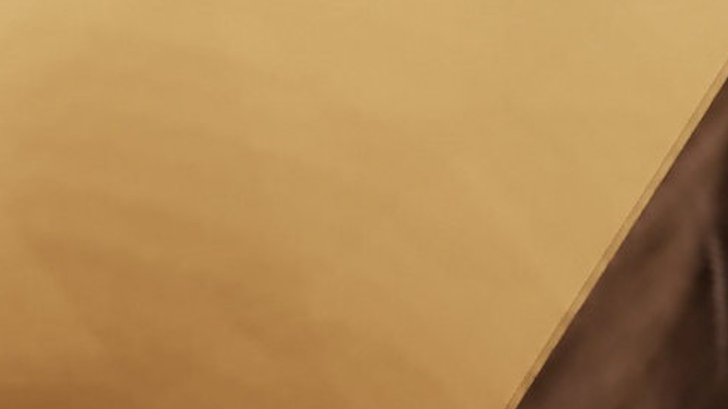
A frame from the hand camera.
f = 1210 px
> i need the depth for pixel [538, 286]
[1] 69 millimeters [2] 129 millimeters
2
> camera to pixel [584, 307] distance pls
[1] 222 millimeters [2] 131 millimeters
2
> Please report the distance between the lens and pixel [167, 45].
[1] 124 millimeters [2] 257 millimeters [3] 532 millimeters [4] 1102 millimeters
1
